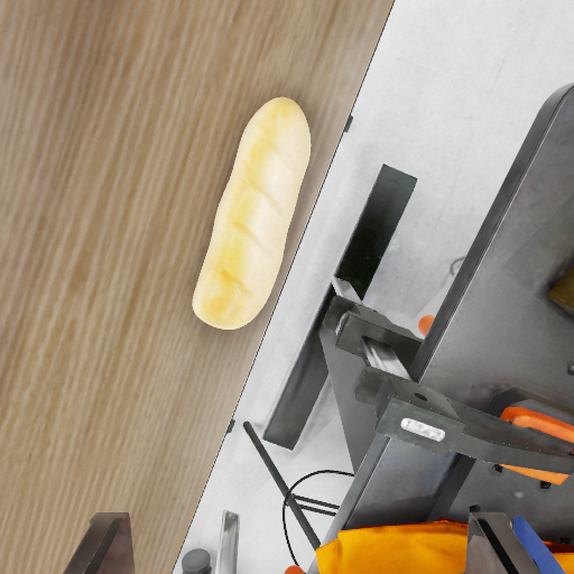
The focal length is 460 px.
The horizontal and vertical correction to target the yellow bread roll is 1.5 centimeters to the left and 5.1 centimeters up.
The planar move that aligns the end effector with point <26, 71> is 11.2 centimeters to the left and 12.0 centimeters up.
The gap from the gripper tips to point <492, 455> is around 12.1 centimeters.
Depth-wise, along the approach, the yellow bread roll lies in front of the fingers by 10.4 centimeters.
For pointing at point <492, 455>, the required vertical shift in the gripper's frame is down.
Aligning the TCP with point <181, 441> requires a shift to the left.
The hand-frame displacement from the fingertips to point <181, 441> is 5.6 centimeters to the left, 5.5 centimeters down and 13.2 centimeters forward.
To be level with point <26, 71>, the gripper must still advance 12.8 centimeters.
